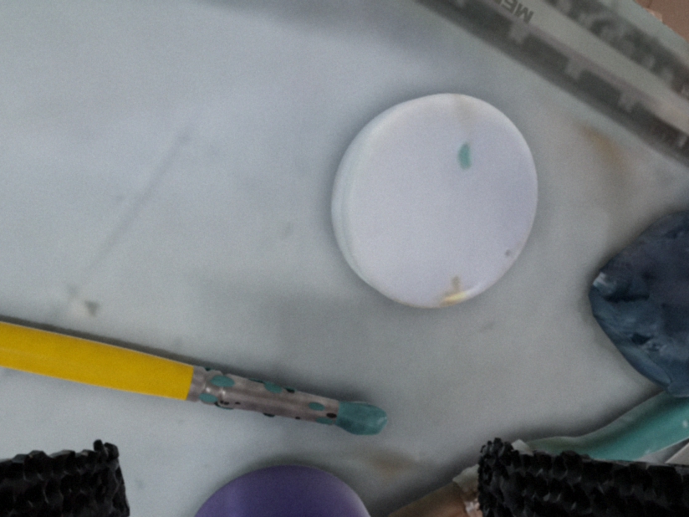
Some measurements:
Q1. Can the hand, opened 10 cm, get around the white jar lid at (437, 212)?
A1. Yes

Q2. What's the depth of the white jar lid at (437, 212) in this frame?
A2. Somewhere near 6.7 in.

